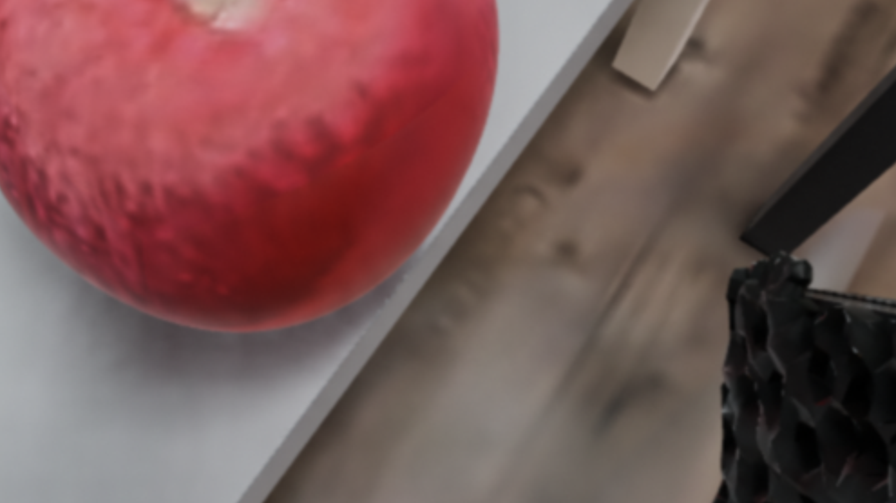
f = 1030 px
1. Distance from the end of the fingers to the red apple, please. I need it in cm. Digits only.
4.9
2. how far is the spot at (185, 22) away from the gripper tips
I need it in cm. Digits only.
6.0
